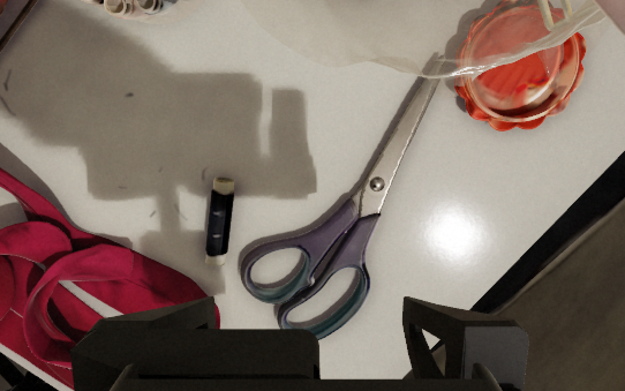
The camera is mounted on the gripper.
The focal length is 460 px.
Give me the range from the camera to the red scalloped round lid at (514, 99).
Answer: approx. 11.9 inches
Give me the range from the camera to the black thread spool at (221, 212).
Answer: approx. 12.1 inches
Give me the range from the camera to the spot at (8, 174).
Answer: approx. 11.3 inches
Give me the range from the camera to the thin dark stick at (9, 31).
Answer: approx. 11.4 inches
Give me the range from the camera to the spot at (501, 332).
Answer: approx. 5.5 inches
Give me the range from the camera to the spot at (452, 389).
Answer: approx. 4.5 inches
Estimate depth: the spot at (7, 314).
Answer: approx. 13.3 inches
Depth of the spot at (209, 368) from the viewer?
Answer: approx. 4.9 inches
